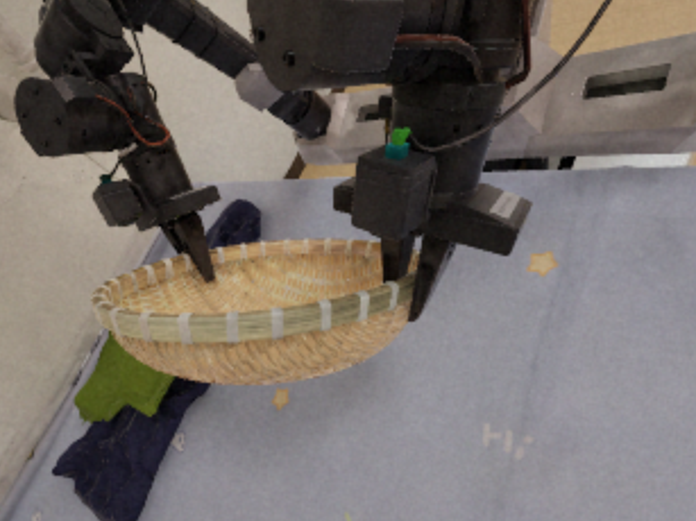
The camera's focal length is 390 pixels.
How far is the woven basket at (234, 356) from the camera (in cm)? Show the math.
Physical span ≈ 19.7 cm
Edge pixels: (108, 329), (412, 297)
Span in pixels = √((412 - 108)² + (329 - 297)²) = 306 px
Depth = focal length × physical span / span in pixels = 390 × 19.7 / 306 = 25.1 cm
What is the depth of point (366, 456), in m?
0.531
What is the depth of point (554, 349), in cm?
46.4
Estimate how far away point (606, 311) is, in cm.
45.5
